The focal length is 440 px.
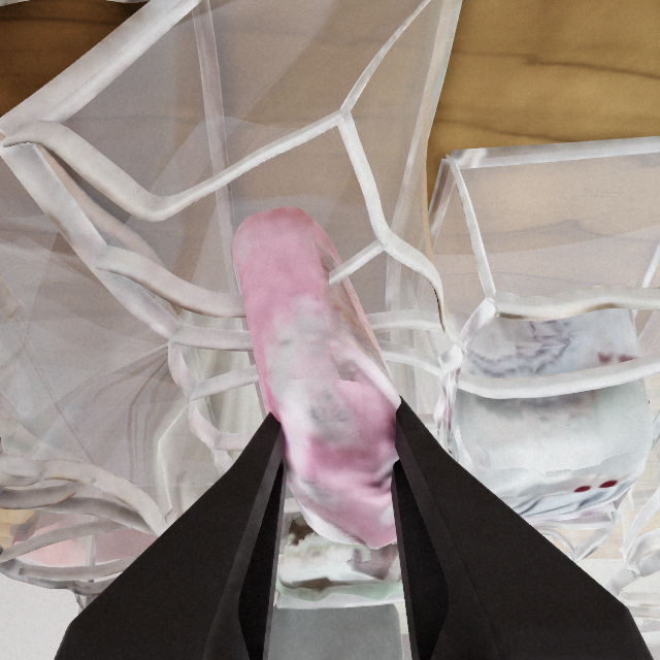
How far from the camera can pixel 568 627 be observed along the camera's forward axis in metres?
0.055

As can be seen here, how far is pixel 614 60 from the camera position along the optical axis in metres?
0.161

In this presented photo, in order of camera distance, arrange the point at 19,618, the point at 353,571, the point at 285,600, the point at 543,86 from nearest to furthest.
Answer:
the point at 543,86 < the point at 353,571 < the point at 285,600 < the point at 19,618

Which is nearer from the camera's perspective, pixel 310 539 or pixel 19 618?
pixel 310 539

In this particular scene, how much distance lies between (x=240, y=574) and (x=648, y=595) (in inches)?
12.18

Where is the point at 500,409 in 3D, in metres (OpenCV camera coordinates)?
(0.072, 0.034, 0.189)

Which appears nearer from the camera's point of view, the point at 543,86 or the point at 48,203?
the point at 48,203

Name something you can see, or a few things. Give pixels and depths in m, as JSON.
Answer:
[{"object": "rolled pink garment", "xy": [336, 414], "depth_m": 0.107}]

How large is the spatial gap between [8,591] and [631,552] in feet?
4.312

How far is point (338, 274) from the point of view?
0.415ft

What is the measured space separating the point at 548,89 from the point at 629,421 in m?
0.131

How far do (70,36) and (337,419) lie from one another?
6.38 inches

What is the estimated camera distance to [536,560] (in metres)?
0.066

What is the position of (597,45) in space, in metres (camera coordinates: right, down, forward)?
(0.095, -0.101, 0.158)

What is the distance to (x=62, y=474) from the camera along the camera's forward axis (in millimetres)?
189

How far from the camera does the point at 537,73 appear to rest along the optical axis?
0.538 ft

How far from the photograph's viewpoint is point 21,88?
16.6 cm

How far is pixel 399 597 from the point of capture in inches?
10.93
